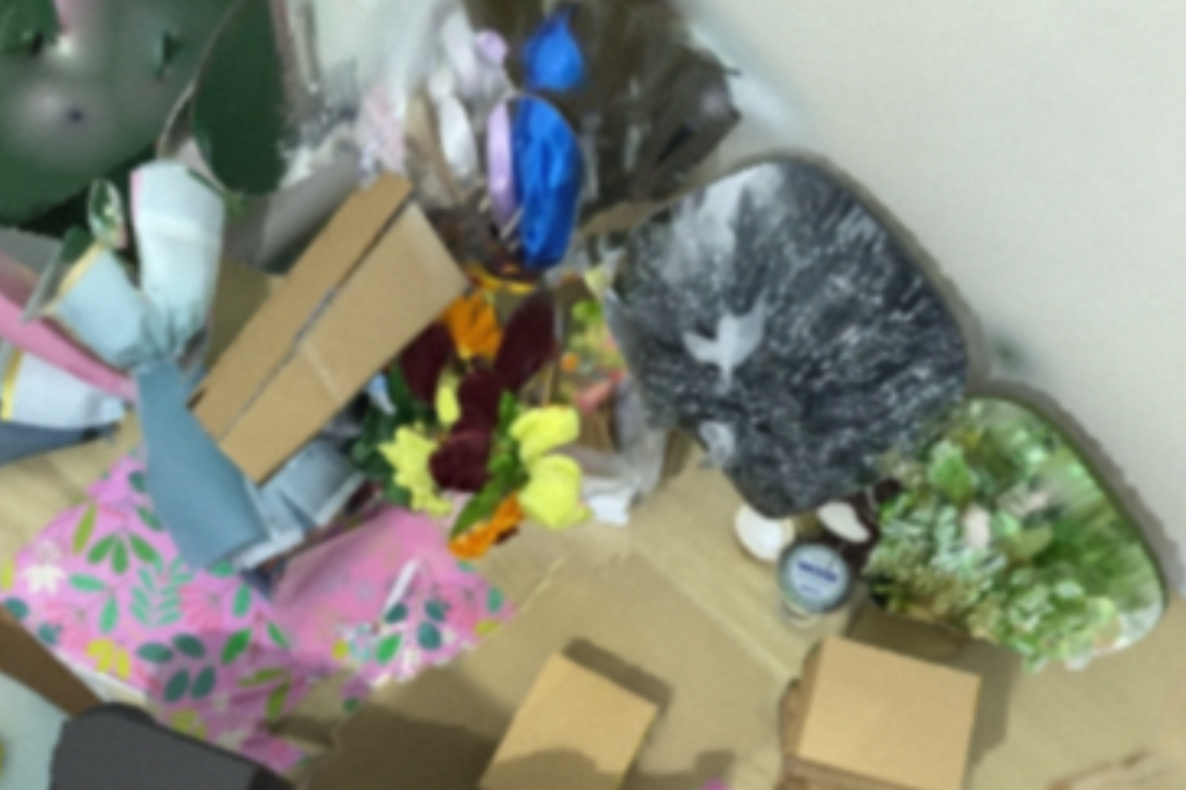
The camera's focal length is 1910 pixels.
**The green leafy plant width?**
around 0.22 metres

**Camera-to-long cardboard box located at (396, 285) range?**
around 1.71 metres

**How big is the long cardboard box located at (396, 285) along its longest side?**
around 0.27 metres

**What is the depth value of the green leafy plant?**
around 1.78 metres

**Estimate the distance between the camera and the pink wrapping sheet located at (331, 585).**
around 1.85 metres

